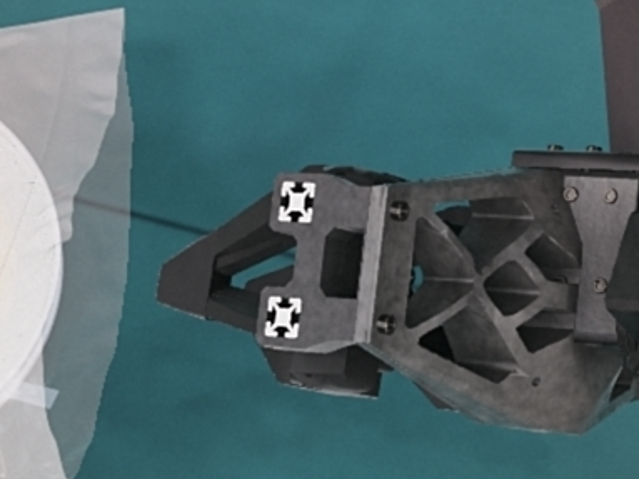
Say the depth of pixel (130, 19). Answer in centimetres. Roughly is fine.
101 cm
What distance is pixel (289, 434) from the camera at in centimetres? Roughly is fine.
91 cm
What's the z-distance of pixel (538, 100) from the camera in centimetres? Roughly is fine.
99 cm
